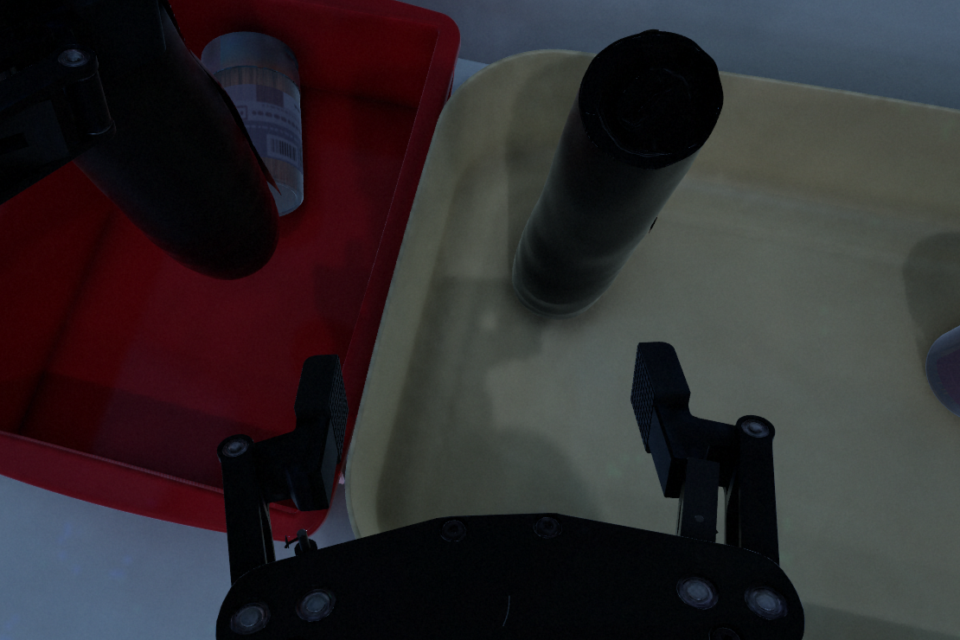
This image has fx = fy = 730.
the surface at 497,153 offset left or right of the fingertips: Right: 0.6 inches
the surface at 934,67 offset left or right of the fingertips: Right: 8.5 inches
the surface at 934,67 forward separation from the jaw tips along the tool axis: 8.2 inches
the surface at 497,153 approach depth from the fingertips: 9.0 inches
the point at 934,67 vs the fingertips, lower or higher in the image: Higher
